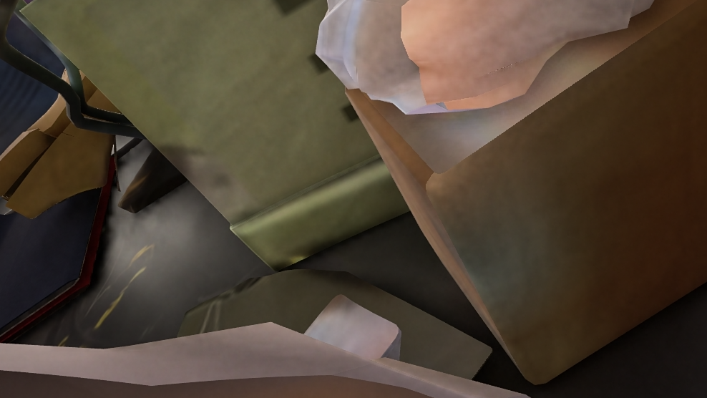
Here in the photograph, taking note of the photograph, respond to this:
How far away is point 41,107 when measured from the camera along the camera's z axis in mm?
415

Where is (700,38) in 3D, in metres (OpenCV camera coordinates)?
(0.047, -0.022, 0.061)

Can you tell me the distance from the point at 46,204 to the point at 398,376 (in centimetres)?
27.0

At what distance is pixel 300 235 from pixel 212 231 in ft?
0.252

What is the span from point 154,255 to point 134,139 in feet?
0.523

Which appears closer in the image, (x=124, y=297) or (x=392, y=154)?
(x=392, y=154)

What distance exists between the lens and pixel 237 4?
0.367 feet

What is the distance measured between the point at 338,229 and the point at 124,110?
8.0cm

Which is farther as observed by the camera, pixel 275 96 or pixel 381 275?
pixel 381 275

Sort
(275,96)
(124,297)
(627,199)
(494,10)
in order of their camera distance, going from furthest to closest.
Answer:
(124,297) > (275,96) > (627,199) > (494,10)

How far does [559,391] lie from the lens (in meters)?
0.104

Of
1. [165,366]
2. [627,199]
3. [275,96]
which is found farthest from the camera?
[275,96]

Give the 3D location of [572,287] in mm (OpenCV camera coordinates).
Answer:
(41, 17, 84)

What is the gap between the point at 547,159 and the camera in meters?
0.064

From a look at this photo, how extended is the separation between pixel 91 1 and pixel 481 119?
0.330 ft

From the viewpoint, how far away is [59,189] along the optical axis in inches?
9.32

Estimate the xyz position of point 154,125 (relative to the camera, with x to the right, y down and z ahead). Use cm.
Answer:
(-5.9, -2.2, 13.2)

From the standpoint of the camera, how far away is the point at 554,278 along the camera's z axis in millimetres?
81

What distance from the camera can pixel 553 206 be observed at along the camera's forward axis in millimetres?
70

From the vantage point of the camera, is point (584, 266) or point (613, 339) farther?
point (613, 339)

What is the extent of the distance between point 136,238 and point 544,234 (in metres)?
0.243

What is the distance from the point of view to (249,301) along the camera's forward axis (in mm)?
162

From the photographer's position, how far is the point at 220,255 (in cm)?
20.5
